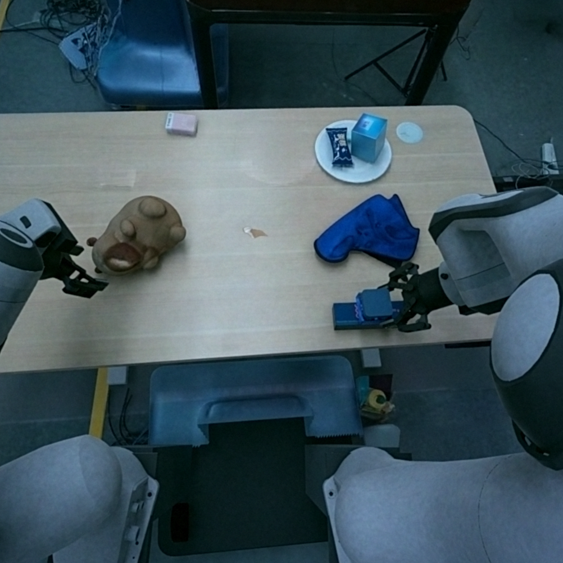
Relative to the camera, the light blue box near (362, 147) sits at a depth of 41.1 inches.
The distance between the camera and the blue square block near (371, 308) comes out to 32.1 inches.
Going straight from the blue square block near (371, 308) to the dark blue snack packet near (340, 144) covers 19.3 inches.
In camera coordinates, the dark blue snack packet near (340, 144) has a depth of 41.9 inches.
